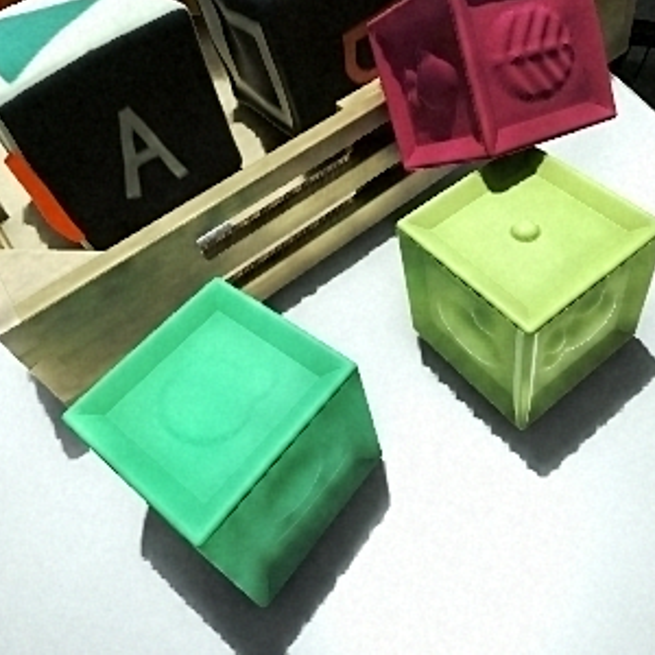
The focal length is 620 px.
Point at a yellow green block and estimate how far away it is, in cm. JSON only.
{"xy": [527, 230], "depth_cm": 17.6}
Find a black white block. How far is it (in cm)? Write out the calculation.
Position in the image: (84, 49)
Opposite edges: (4, 157), (198, 41)
Size in pixels = sqrt((198 - 4)^2 + (157 - 41)^2) = 226 px
True size ≈ 8.0 cm
Depth = focal length * true size / size in pixels = 620 * 8.0 / 226 = 21.9 cm
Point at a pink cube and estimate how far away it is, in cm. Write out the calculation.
Position in the image: (531, 33)
Opposite edges: (382, 82), (602, 38)
Size in pixels = sqrt((602 - 382)^2 + (82 - 38)^2) = 224 px
True size ≈ 7.4 cm
Depth = focal length * true size / size in pixels = 620 * 7.4 / 224 = 20.5 cm
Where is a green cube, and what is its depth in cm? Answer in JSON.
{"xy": [254, 439], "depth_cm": 14.8}
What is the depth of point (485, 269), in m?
0.171
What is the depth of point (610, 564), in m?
0.165
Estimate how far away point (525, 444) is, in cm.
19.0
